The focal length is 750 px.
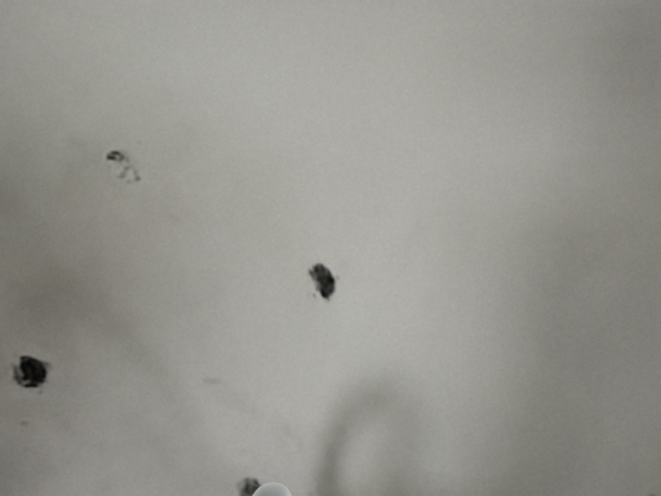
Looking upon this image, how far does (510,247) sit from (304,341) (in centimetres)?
7.3

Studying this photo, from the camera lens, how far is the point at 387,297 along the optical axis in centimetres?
23.8

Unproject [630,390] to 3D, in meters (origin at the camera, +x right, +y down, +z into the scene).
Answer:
(0.094, 0.045, 0.237)

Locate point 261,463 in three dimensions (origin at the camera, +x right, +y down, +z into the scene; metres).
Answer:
(-0.021, 0.065, 0.227)

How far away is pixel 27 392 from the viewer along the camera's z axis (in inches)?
8.97

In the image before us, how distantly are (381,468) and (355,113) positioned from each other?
4.46 inches

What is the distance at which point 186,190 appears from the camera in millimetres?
241

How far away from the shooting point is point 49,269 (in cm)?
23.5

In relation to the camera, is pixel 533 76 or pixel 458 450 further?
pixel 533 76

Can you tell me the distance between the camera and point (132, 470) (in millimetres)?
225

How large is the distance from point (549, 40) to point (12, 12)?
18.0 centimetres

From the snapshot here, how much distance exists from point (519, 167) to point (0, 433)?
182 mm

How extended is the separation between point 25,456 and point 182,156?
103 millimetres

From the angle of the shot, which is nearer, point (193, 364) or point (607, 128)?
point (193, 364)

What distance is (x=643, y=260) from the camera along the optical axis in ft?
0.802

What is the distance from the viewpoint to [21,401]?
227 mm

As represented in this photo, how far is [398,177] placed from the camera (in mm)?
245

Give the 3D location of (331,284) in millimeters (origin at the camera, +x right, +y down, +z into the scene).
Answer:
(0, 12, 238)

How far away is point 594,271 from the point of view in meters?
0.243

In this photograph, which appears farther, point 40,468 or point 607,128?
point 607,128

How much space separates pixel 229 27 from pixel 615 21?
13.2cm
